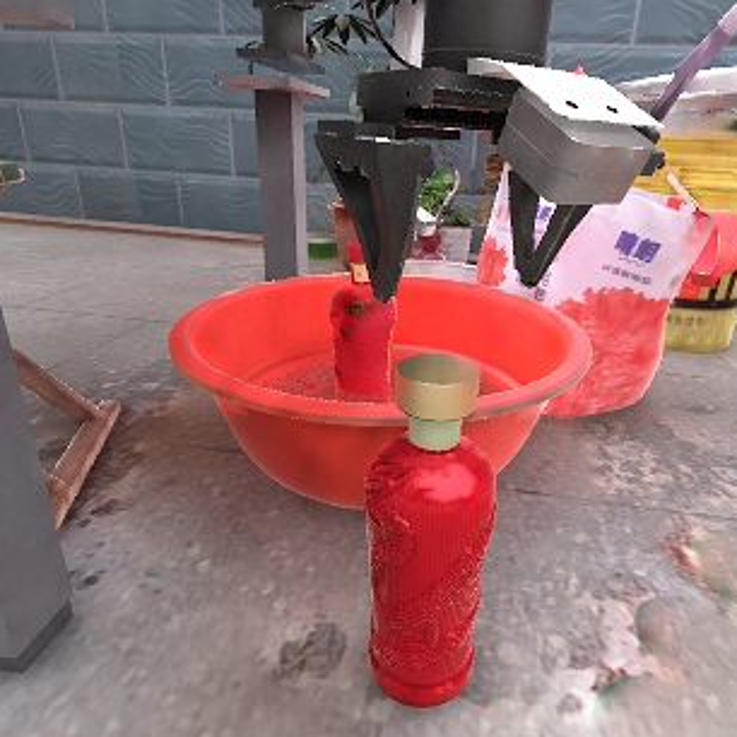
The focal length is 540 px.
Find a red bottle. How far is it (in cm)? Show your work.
Pixel: (403, 487)
Edges: (368, 559), (483, 559)
Apparent size = 483 - 368 = 115 px
Physical size ~ 7.1 cm
Depth = focal length * physical size / apparent size = 540 * 7.1 / 115 = 33.3 cm
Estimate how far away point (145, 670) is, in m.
0.382
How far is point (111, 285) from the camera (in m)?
1.295
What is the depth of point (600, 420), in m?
0.764
